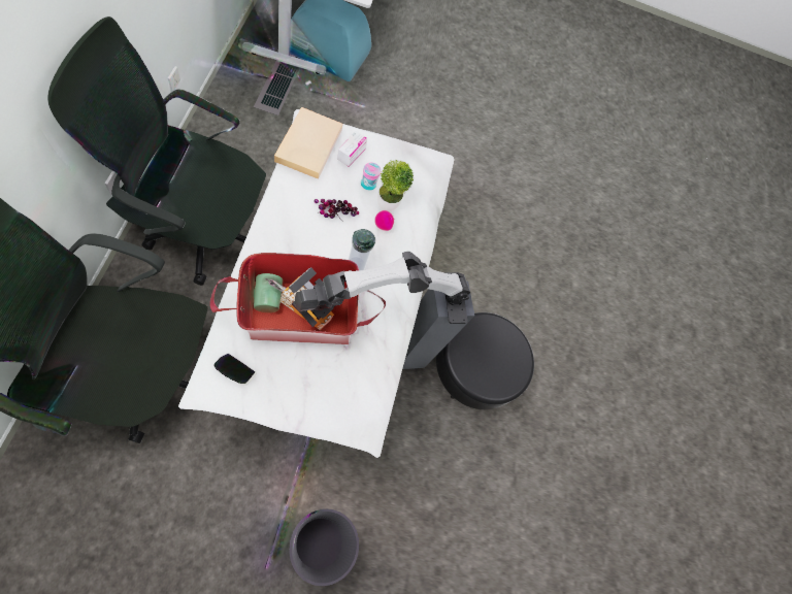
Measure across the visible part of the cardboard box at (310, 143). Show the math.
Real span ~ 18.3 cm
Edge pixels: (287, 132), (330, 153)
Span in the image = sqrt((330 - 287)**2 + (153 - 132)**2) = 48 px
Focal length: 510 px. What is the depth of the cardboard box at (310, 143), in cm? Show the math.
Distance = focal length * real span / span in the image = 510 * 18.3 / 48 = 194.4 cm
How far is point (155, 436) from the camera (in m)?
2.130
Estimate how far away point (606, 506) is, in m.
2.418
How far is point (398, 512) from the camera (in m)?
2.214
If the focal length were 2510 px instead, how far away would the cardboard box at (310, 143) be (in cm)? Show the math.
Distance = focal length * real span / span in the image = 2510 * 18.3 / 48 = 956.9 cm
